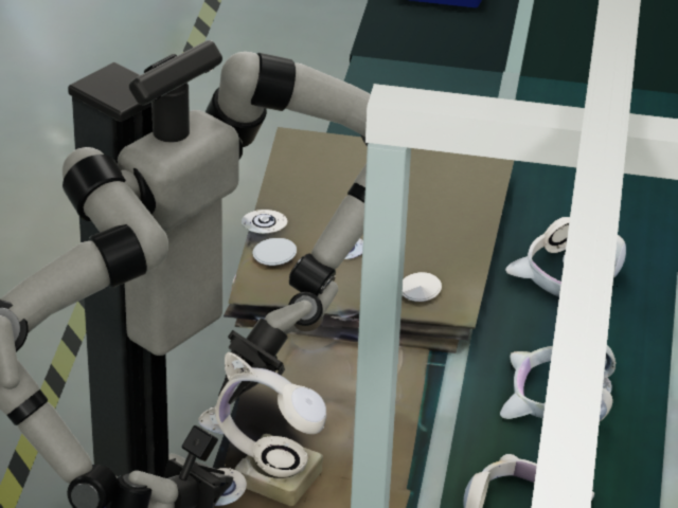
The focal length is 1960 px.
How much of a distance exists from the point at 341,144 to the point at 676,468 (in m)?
1.074

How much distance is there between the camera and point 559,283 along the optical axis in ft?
12.098

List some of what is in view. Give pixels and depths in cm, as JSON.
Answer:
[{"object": "white speaker disc", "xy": [231, 497], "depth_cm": 313.5}, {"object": "white headphones", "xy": [309, 417], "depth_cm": 315.1}]

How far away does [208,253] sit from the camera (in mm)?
3344

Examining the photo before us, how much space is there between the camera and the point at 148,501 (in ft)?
9.870

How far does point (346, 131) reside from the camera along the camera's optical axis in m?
4.143

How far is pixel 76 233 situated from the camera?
499.9cm

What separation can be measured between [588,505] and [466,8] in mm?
3321

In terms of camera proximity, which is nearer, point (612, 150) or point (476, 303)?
point (612, 150)

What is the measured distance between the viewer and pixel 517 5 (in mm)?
4600

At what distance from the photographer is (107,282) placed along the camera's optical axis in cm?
303.9

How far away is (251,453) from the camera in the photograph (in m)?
3.260

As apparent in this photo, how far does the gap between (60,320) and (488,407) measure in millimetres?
1576

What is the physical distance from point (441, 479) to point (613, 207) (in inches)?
67.08

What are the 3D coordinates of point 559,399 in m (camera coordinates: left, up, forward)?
(-0.162, -0.107, 1.436)

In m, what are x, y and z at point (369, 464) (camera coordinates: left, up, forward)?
(-0.032, -0.221, 2.059)

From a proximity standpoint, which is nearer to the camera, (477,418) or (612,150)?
(612,150)
